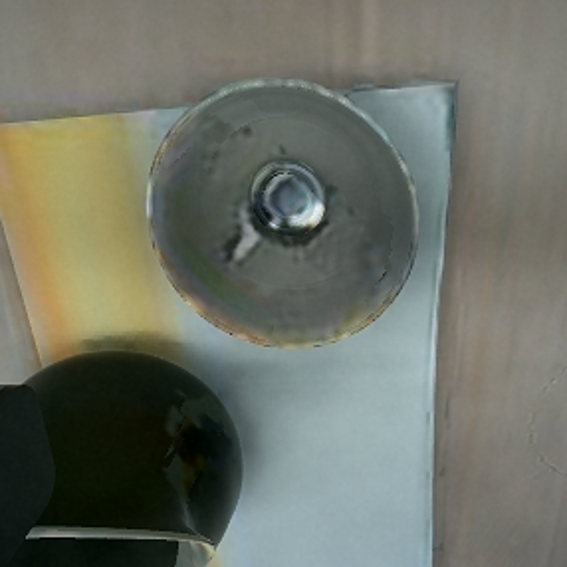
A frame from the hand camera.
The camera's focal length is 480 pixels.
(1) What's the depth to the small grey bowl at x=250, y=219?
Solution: Depth: 15.3cm.
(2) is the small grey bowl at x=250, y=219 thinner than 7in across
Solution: Yes.
